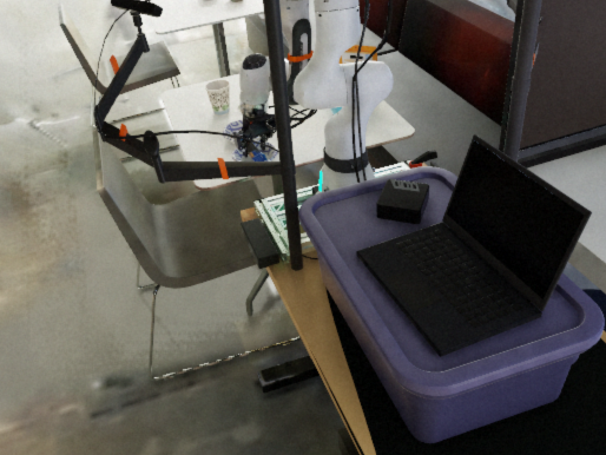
Q: Can you estimate how far the storage tub lid at pixel [545, 337] is from the chair at pixel [185, 244]?
A: around 1.38m
Q: What is the distance between the camera and the storage tub lid at pixel [545, 337]?
A: around 1.14m
Q: What's the depth of the small computer at pixel [395, 199] in this frame?
A: around 1.42m
